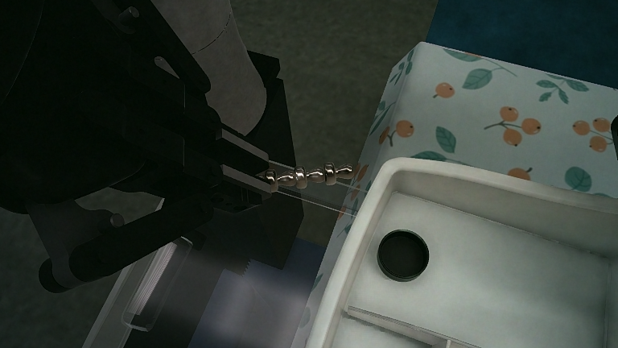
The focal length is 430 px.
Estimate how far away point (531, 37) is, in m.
0.573
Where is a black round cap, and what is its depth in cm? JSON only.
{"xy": [412, 259], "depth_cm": 25.1}
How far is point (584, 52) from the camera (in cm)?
55.8
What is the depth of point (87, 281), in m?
0.127
